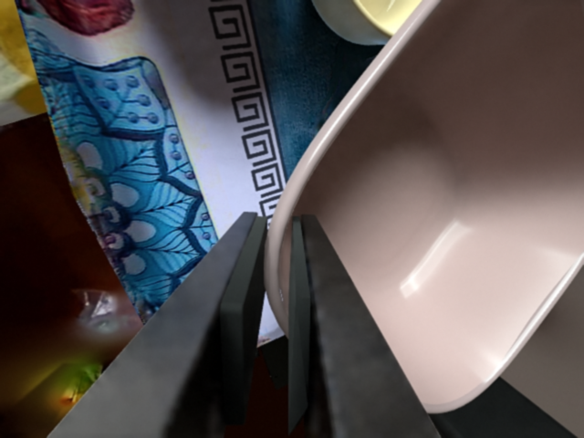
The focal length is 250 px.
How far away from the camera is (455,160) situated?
0.512 feet

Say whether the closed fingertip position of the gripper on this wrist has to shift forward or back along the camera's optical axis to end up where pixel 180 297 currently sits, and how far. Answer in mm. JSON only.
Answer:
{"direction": "back", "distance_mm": 42}

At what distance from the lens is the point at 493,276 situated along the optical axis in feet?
0.48

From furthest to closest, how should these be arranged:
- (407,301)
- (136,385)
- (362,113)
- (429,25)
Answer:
(407,301), (362,113), (429,25), (136,385)

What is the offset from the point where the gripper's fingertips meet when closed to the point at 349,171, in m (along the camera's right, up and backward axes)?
(0.035, 0.036, -0.061)

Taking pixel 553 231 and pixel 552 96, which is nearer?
pixel 552 96

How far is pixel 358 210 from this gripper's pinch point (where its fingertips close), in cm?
8.3

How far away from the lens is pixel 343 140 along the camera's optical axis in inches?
5.10

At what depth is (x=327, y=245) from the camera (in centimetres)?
5.2

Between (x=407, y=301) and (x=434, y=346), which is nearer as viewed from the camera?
(x=434, y=346)

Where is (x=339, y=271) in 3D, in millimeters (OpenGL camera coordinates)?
(8, -9, -42)

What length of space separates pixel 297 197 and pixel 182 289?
34mm

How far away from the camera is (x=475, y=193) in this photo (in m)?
0.16

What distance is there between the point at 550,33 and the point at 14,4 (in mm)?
391

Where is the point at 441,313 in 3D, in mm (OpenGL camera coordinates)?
(88, -56, -150)

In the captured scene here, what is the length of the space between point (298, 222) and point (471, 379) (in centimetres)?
13.3

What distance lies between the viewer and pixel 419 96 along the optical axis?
0.434ft

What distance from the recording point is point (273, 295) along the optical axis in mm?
64

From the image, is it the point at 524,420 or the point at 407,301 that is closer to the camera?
the point at 407,301

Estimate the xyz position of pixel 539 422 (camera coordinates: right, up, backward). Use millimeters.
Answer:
(332, -273, -338)

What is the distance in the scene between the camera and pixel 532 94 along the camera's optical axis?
111 millimetres

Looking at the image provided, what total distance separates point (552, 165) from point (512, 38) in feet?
0.24

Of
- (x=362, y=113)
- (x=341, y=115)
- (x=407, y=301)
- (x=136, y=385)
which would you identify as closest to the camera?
(x=136, y=385)

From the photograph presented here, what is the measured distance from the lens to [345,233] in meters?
0.15

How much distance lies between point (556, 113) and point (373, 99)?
7.9 cm

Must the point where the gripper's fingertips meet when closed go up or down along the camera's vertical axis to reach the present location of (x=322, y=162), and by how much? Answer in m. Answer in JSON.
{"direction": "up", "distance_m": 0.038}

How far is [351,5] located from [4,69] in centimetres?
35.3
